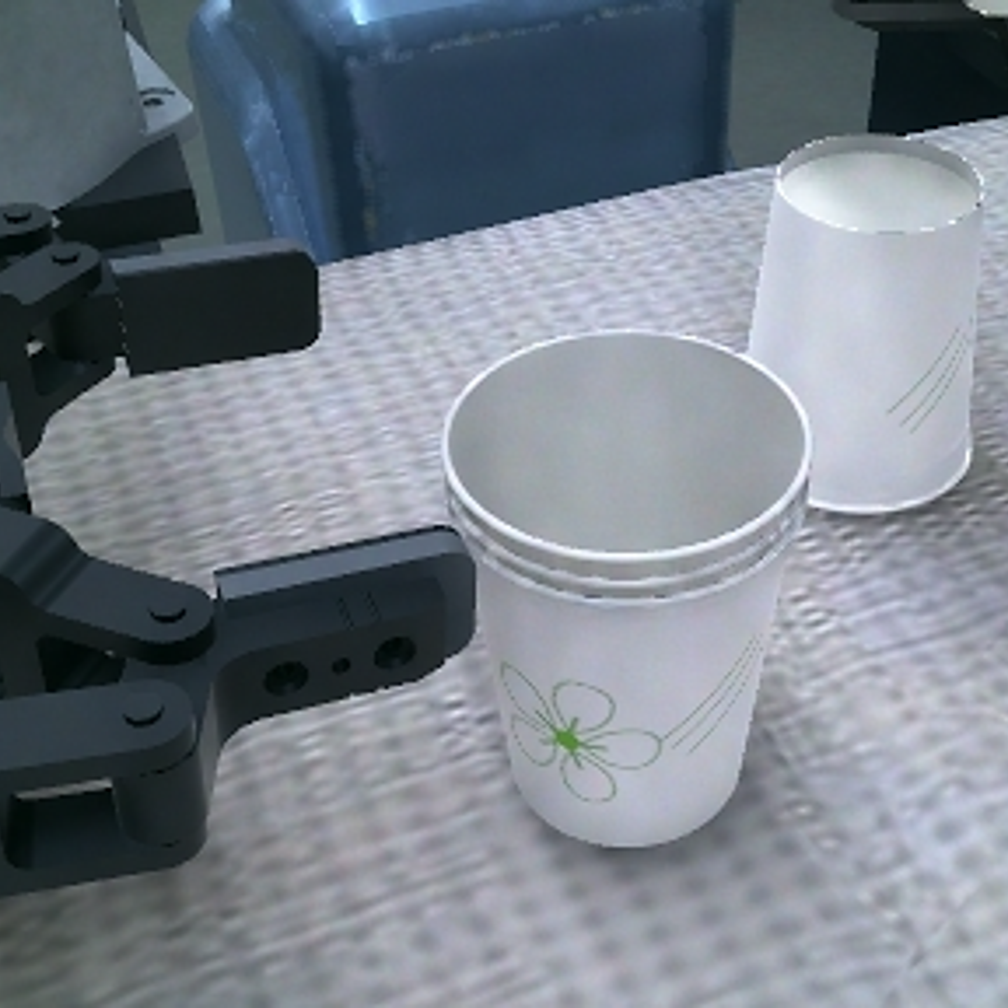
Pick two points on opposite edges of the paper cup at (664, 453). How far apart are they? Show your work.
Real size ≈ 7.0 cm
Edges: (441, 453), (812, 453)
Apparent size = 812 - 441 = 371 px
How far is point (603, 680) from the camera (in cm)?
28.0
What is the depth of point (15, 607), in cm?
20.3
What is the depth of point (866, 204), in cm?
37.8
